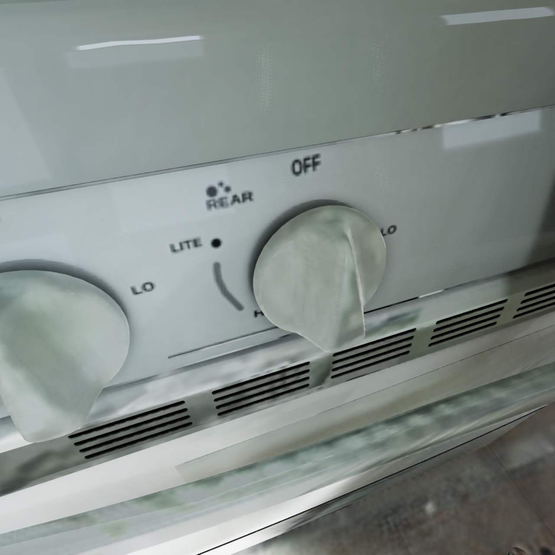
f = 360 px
How far is the stove knob at (x=316, y=283) located from point (x=413, y=422)? 8.1 centimeters
How much is the distance from point (x=429, y=395) to point (x=51, y=477)? 28.0 centimeters
How do point (x=51, y=477) and the stove knob at (x=316, y=283) compare, which is closer to the camera? the stove knob at (x=316, y=283)
Tell me the distance from the viewpoint to point (x=140, y=4). 7.5 centimeters
Could you check if point (x=413, y=422) is closer to the camera than 36 centimeters? (yes/no) yes
